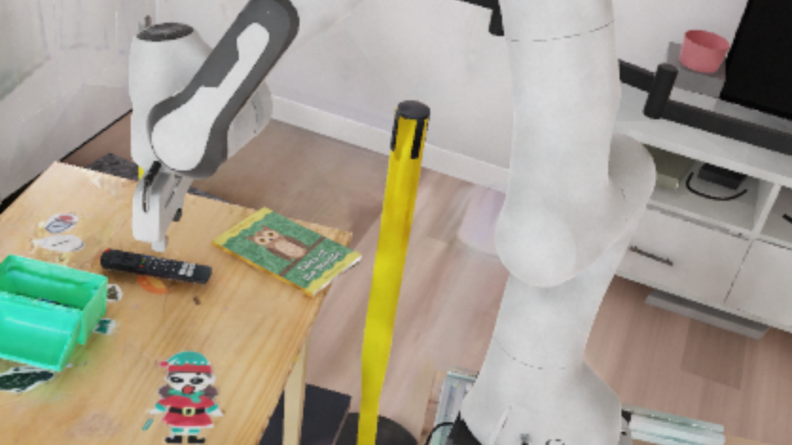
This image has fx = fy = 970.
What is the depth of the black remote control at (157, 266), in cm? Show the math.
Physical span ~ 15.5 cm
Edges: (100, 257), (210, 276)
Span in pixels = sqrt((210 - 100)**2 + (276 - 257)**2) = 112 px
Distance from the camera = focal length * physical span / span in pixels = 970 * 15.5 / 112 = 134.2 cm
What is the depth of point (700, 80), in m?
2.838
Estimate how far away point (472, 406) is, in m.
1.224
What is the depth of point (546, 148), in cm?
96.7
